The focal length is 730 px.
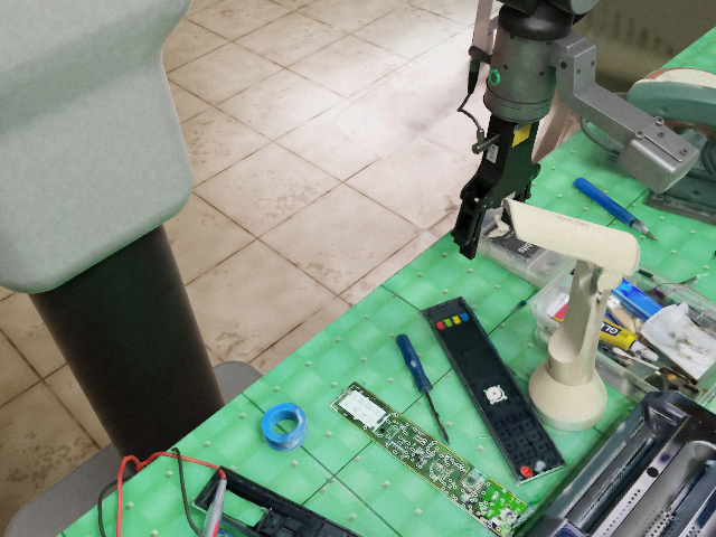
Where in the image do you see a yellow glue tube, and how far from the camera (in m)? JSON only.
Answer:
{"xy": [605, 335], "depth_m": 0.677}

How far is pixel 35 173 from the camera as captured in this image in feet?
1.596

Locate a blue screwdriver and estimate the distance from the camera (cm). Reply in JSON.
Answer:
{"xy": [591, 188], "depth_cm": 84.5}

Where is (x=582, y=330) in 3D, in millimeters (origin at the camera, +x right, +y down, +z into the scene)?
(175, 48, 568)

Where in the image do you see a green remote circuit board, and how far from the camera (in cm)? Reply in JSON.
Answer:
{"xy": [441, 472], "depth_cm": 61.1}

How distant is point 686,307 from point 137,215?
1.625 feet

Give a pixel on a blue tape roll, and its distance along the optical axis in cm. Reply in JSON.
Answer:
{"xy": [271, 417], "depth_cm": 64.7}

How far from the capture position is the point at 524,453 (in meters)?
0.617

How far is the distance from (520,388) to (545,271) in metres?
0.138

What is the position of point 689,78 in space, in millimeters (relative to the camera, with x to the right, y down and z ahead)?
(429, -245, 942)

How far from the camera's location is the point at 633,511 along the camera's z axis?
0.508m

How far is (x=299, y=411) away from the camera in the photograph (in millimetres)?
647

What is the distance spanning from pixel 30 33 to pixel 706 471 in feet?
1.765

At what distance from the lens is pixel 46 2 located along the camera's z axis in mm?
419

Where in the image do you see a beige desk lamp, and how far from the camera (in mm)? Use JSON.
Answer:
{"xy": [555, 384], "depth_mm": 612}

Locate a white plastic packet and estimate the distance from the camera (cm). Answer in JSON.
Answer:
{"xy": [696, 340], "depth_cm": 65.8}

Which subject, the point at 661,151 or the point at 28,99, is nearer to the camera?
the point at 28,99

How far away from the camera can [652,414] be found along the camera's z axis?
1.930 ft

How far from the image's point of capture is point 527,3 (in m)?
0.535

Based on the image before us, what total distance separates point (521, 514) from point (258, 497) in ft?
0.704

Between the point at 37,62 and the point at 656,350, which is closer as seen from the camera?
the point at 37,62

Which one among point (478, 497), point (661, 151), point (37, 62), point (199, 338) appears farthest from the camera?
point (199, 338)

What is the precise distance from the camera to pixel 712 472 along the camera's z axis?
0.529 metres
